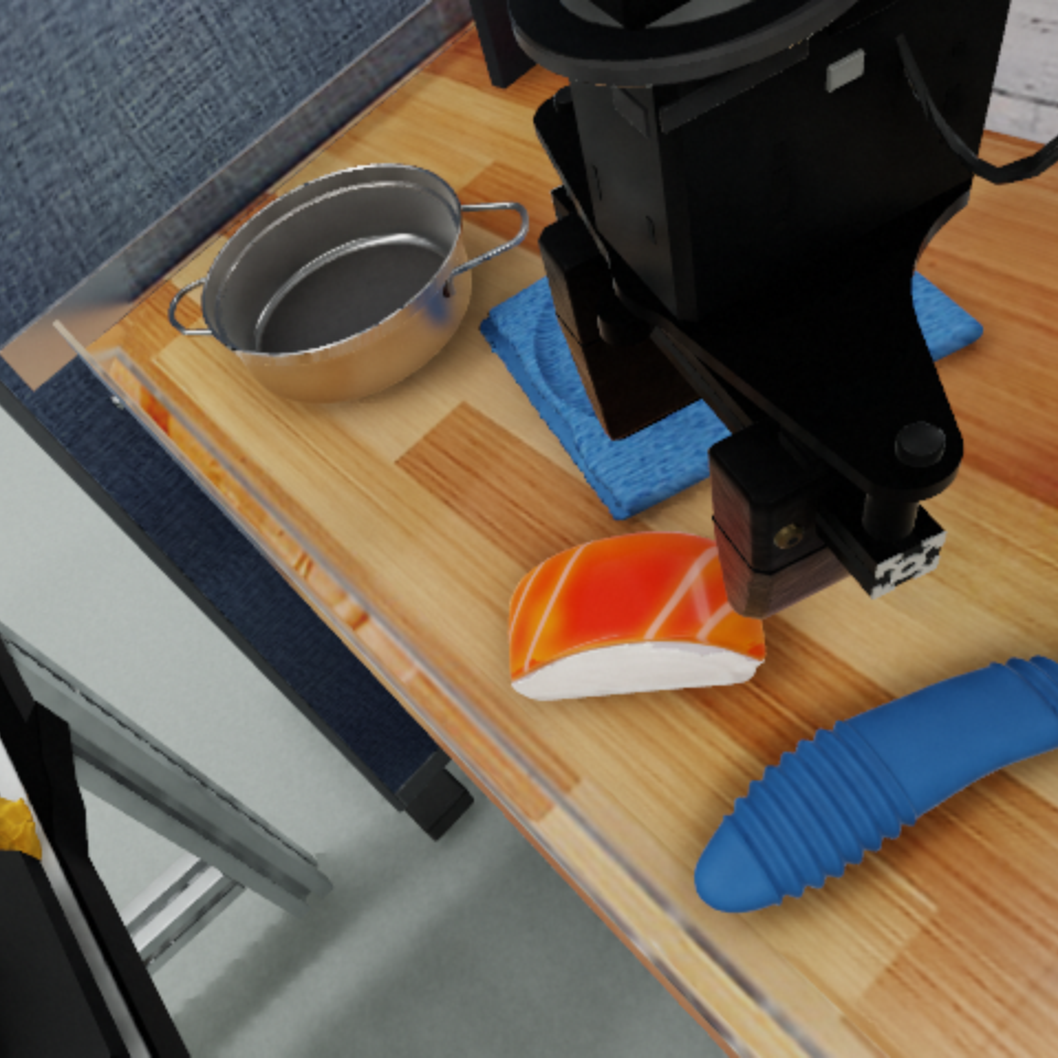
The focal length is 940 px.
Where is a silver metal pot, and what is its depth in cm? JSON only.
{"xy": [285, 281], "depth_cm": 38.3}
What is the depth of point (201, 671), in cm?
99.4
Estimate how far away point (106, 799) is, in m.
0.577
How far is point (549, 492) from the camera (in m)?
0.281
